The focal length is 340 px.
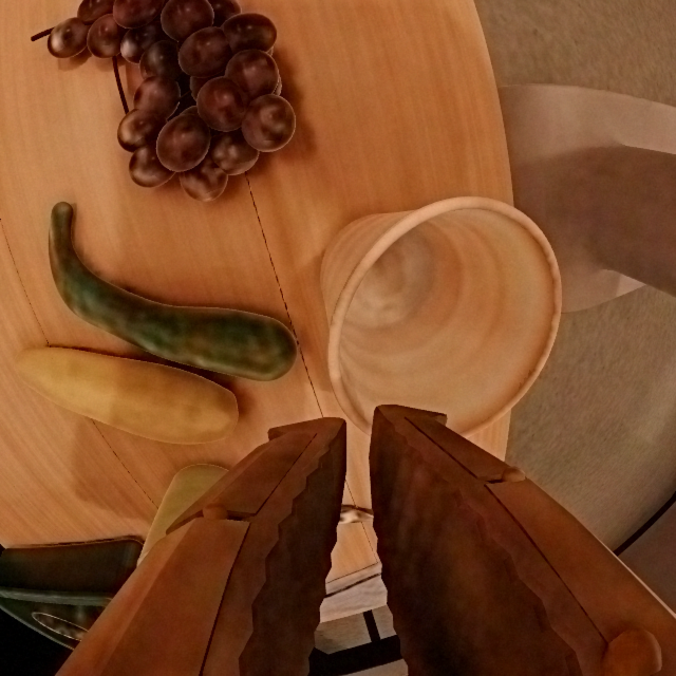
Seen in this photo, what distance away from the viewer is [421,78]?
0.145 meters

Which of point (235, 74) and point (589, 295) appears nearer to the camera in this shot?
point (235, 74)

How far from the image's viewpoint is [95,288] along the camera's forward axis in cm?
13.9

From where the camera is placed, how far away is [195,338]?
5.88 inches

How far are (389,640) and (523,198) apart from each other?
0.937 metres

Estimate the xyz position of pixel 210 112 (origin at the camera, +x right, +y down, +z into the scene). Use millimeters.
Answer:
(-48, -86, 106)

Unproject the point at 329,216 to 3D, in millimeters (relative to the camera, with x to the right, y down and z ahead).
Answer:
(-5, -62, 169)

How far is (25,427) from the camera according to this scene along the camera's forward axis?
0.174m

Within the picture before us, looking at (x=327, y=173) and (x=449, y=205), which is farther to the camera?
(x=327, y=173)

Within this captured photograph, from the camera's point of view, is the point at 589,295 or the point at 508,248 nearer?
the point at 508,248

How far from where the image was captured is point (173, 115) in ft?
0.425

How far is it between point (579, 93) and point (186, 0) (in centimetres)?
47.9

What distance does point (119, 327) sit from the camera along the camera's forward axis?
0.144 m

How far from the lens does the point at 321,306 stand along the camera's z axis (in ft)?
0.619

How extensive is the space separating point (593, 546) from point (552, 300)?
10.9cm

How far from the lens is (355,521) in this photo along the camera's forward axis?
0.270m

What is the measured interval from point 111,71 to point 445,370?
227 millimetres

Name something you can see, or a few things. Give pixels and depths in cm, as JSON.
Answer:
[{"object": "cup", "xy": [431, 289], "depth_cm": 19.0}, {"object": "dark purple grapes", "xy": [203, 149], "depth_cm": 11.5}, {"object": "dark green curved vegetable", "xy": [260, 357], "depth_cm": 15.7}]
